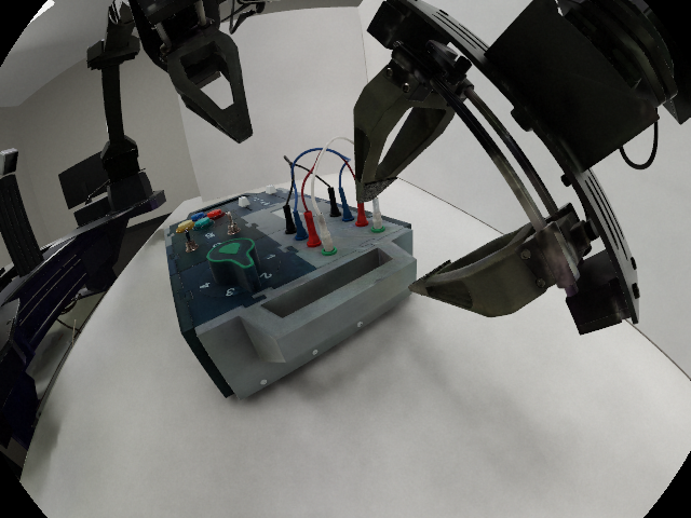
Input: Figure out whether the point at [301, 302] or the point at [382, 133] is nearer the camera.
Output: The point at [382, 133]
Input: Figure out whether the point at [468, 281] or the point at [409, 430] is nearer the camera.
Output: The point at [468, 281]
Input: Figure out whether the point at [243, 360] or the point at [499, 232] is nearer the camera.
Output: The point at [243, 360]
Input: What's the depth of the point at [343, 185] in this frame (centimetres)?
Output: Approx. 75.9 cm
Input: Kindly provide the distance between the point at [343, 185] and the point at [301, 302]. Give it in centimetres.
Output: Approx. 61.6 cm
